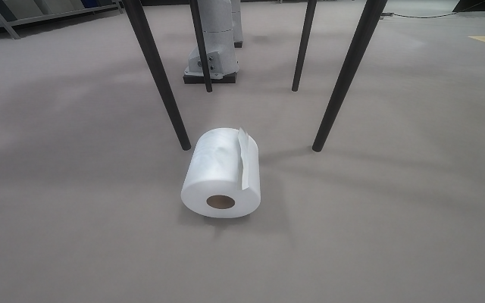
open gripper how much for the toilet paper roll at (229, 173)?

10.3 centimetres.

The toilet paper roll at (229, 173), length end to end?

14.7 centimetres.

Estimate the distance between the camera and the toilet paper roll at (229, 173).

20.7 centimetres.

